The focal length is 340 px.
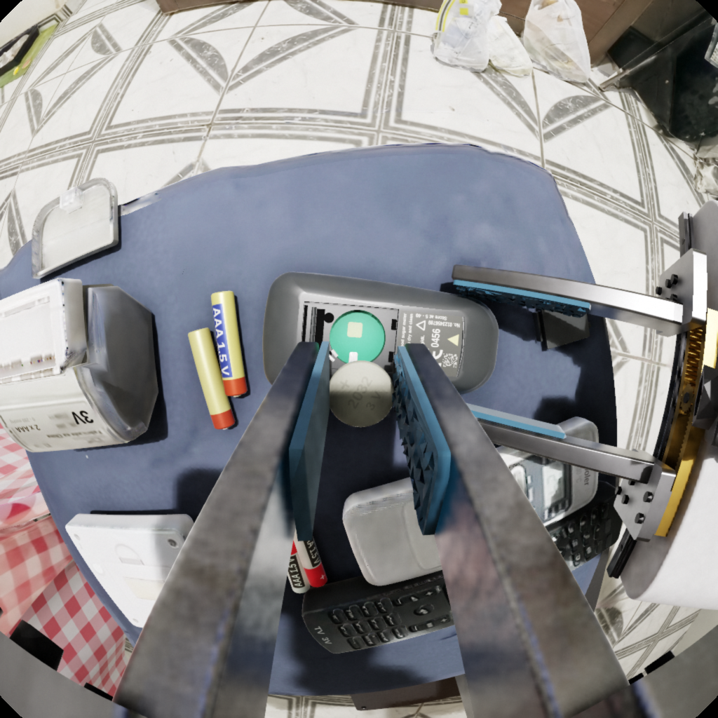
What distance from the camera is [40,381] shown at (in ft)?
0.269

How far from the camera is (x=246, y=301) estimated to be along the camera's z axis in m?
0.137

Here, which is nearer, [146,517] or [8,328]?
[8,328]

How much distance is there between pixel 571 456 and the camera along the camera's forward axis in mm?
98

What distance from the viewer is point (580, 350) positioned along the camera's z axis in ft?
0.493

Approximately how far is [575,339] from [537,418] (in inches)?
1.74

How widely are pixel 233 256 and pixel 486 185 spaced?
0.393 feet

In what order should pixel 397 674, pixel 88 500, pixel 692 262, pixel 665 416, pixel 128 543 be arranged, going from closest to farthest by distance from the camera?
pixel 692 262 < pixel 665 416 < pixel 128 543 < pixel 88 500 < pixel 397 674

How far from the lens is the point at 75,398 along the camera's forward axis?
0.283 ft

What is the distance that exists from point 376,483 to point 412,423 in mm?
94

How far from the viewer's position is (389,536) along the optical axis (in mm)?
133

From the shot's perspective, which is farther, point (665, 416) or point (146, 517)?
point (146, 517)

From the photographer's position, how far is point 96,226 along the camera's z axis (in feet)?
0.406

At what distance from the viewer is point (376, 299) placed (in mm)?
121

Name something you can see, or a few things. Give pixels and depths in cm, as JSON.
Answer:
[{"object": "gold battery", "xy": [200, 338], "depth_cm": 12.8}, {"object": "white shopping bag", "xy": [545, 41], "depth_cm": 57.8}, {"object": "clear plastic lid", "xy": [59, 239], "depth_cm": 12.2}, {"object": "coin battery", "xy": [363, 387], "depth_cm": 9.8}, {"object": "printed shopping bag", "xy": [465, 29], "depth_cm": 54.1}]

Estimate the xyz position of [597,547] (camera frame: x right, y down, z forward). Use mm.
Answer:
(138, 109, 141)

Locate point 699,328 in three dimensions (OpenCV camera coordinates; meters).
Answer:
(0.126, -0.011, 0.080)

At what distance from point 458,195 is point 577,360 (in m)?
0.102
